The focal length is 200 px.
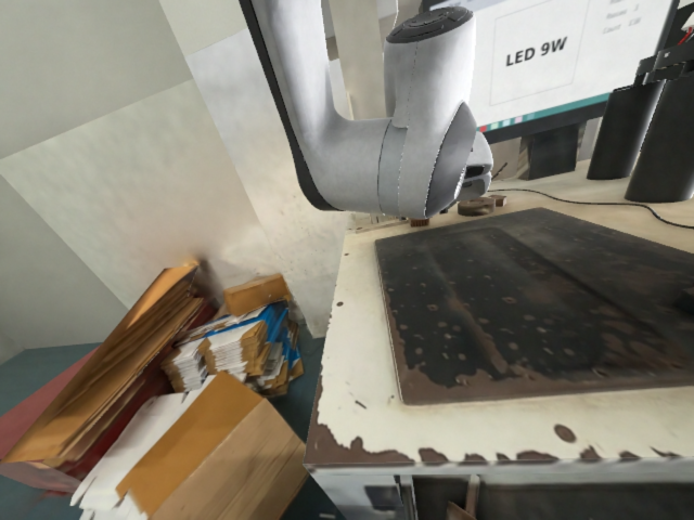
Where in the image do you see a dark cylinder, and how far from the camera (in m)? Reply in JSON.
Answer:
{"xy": [638, 100], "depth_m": 0.361}

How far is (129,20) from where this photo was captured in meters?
0.789

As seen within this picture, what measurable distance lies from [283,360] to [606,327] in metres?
1.232

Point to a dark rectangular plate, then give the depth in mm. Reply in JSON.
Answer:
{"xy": [467, 297], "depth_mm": 227}

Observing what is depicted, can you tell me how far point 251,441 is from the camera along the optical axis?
2.269ft

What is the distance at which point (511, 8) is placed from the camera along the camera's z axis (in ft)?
1.261

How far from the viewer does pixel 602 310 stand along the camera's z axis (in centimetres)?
17.7

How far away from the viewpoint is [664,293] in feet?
0.582

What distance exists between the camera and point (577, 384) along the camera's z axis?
13.6 centimetres

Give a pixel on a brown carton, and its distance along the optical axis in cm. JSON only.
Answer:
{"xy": [254, 288], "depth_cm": 109.8}

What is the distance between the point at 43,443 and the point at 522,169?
1.591 metres

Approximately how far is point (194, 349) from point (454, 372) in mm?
1198

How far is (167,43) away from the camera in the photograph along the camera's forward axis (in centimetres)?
81.1

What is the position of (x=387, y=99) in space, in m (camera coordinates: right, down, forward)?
(0.043, -0.169, 0.214)

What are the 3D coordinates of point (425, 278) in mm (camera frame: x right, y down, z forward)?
(105, 25, 273)

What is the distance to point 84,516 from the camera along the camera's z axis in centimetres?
66.4

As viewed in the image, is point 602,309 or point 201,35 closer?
point 602,309

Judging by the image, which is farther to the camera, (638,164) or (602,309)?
(638,164)

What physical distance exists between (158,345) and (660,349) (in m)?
1.368

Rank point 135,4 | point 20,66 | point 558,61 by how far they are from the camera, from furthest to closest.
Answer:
point 20,66, point 135,4, point 558,61
